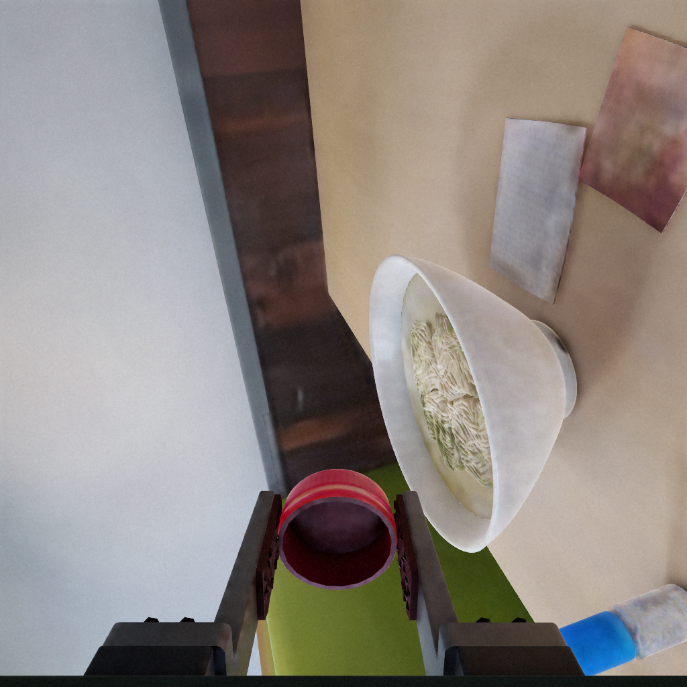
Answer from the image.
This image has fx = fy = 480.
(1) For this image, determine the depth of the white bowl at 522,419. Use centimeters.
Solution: 25.6 centimeters
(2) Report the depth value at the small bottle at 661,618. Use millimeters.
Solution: 262 millimeters
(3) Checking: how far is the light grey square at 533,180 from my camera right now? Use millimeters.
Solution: 325 millimeters
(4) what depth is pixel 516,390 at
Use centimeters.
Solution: 25.7 centimeters
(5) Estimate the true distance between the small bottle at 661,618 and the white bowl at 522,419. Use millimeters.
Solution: 133 millimeters
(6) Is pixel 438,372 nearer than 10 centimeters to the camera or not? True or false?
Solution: false
